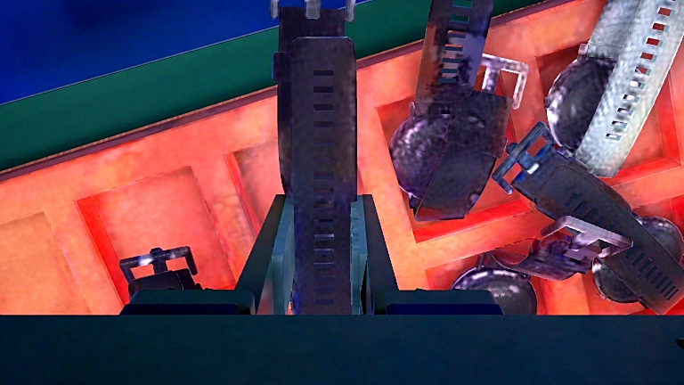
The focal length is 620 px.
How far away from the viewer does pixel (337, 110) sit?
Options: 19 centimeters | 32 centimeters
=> 19 centimeters
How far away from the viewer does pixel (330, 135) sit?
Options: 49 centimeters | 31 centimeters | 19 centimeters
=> 19 centimeters
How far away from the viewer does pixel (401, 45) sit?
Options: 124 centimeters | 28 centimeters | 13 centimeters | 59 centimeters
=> 28 centimeters
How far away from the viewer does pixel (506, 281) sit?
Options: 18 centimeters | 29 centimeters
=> 29 centimeters
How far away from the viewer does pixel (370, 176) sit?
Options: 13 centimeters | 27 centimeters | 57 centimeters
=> 27 centimeters
